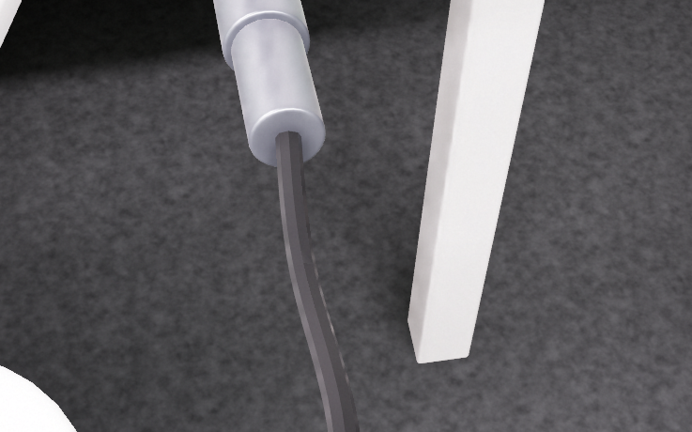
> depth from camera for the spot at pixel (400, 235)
~1.24 m
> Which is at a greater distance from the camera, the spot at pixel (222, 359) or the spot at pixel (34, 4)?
the spot at pixel (34, 4)
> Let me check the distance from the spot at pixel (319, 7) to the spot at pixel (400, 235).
~0.28 m
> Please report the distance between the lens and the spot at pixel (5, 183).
~1.25 m
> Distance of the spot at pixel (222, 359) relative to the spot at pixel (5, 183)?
~0.26 m
